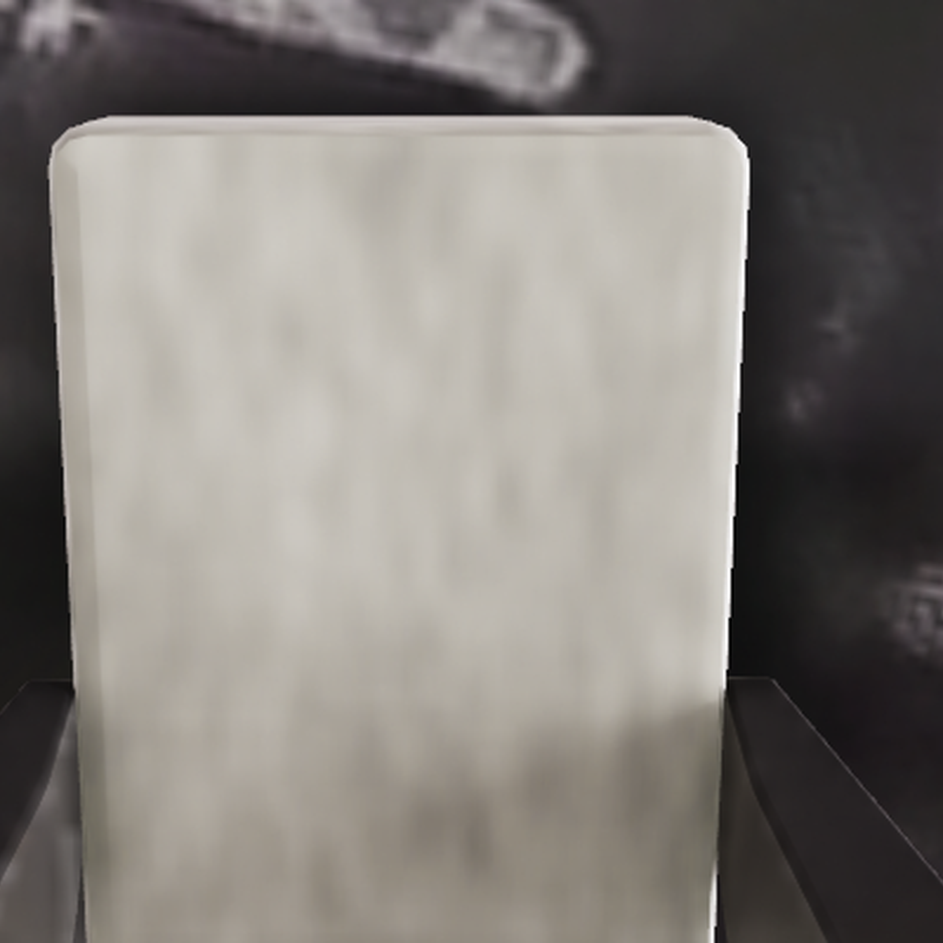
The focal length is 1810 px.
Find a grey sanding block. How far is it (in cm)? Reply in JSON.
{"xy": [458, 496], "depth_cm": 13.8}
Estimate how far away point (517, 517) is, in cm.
13.8
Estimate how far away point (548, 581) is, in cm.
14.0
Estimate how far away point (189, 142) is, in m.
0.132
